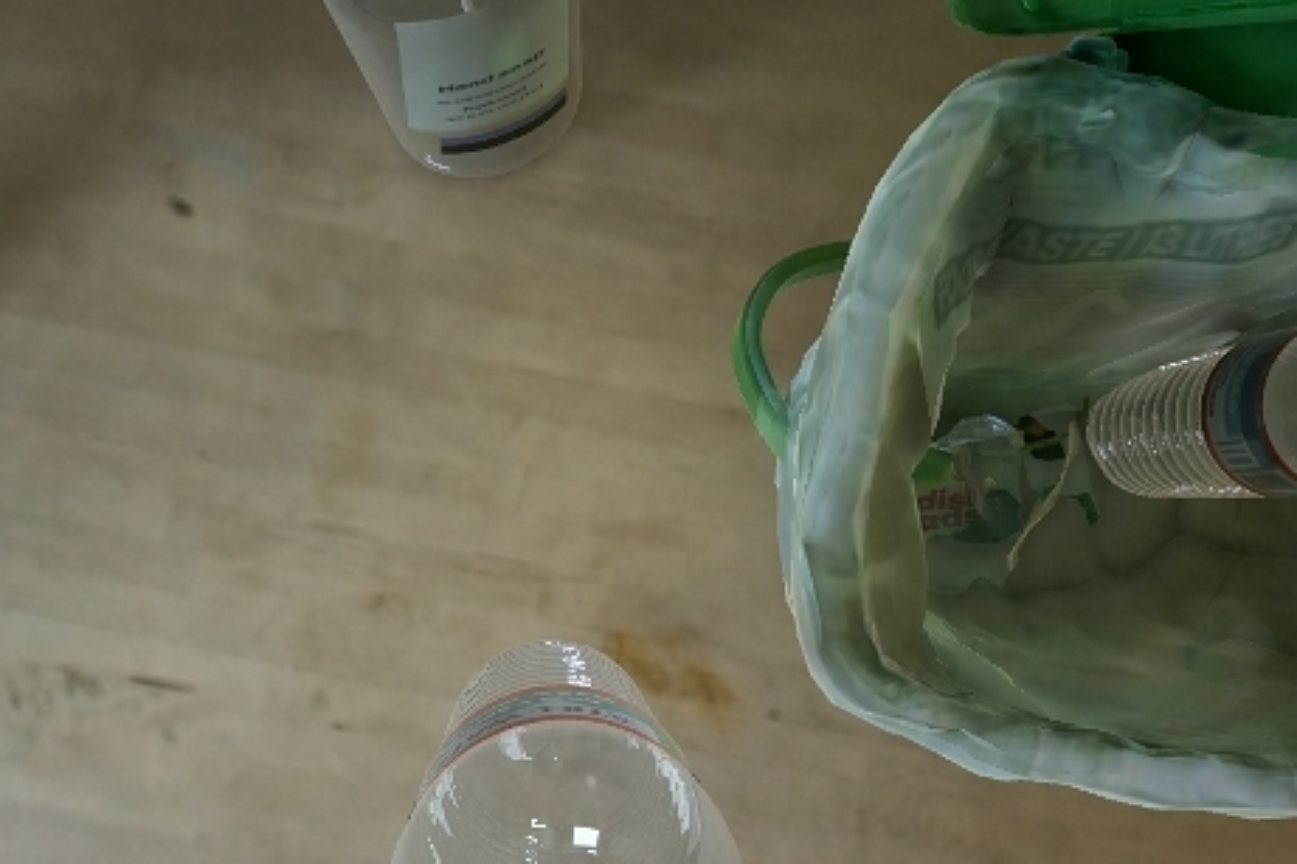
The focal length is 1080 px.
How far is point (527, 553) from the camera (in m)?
0.52
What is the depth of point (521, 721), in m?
0.20
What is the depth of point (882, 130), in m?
0.52
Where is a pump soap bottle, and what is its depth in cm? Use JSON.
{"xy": [505, 23], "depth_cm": 36.1}
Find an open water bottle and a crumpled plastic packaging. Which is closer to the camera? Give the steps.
Open water bottle: at (1216, 412), depth ~ 39.6 cm
Crumpled plastic packaging: at (952, 488), depth ~ 48.8 cm
Comparison: 39.6 < 48.8
Answer: open water bottle
